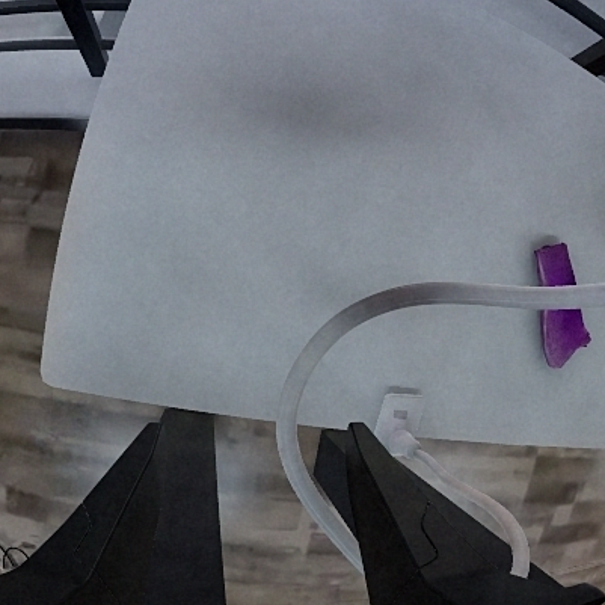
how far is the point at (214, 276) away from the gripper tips 0.308 m
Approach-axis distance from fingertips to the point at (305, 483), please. 0.051 m
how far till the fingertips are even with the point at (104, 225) 0.307 m
